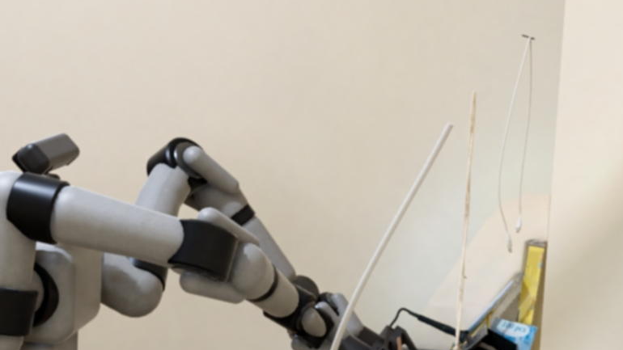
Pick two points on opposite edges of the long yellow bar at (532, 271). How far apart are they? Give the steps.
Real span ≈ 15.6 cm
Edge pixels: (524, 323), (538, 240)
Apparent span = √((538 - 524)² + (323 - 240)²) = 84 px
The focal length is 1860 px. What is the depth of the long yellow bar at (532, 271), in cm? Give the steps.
Distance from the camera = focal length · real span / apparent span = 1860 · 15.6 / 84 = 345.4 cm
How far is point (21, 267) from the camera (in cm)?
247.6
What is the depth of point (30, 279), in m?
2.500
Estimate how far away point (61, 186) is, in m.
2.463
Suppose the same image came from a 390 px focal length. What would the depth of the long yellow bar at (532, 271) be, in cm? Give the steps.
Distance from the camera = focal length · real span / apparent span = 390 · 15.6 / 84 = 72.4 cm
